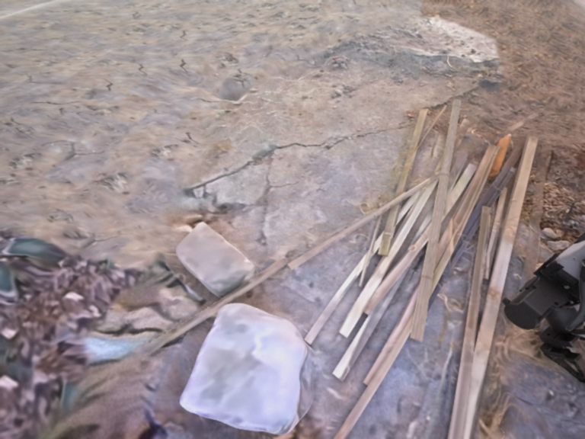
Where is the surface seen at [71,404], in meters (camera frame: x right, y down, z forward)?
(-0.472, 0.395, 0.631)

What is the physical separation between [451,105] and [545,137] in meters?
0.351

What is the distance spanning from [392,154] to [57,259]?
111.8cm

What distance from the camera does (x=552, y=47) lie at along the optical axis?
4.771ft

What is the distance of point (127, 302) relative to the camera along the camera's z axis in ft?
2.578

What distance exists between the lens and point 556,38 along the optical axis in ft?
4.959

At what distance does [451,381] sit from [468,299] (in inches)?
7.81

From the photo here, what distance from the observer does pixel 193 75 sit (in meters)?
1.530

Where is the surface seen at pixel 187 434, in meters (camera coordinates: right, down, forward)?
(-0.214, 0.437, 0.600)

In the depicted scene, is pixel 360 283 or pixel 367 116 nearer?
pixel 360 283

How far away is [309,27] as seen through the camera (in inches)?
66.77

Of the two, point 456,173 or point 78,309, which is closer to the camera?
point 78,309

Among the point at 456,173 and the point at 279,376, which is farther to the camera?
the point at 456,173

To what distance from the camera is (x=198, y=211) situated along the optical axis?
3.275ft

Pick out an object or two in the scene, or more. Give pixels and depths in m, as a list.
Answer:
- large white stone block (275, 365): 0.611 m

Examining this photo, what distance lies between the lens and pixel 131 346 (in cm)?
68.7

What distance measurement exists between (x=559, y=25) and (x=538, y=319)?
6.211 feet

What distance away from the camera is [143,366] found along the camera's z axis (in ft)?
2.095
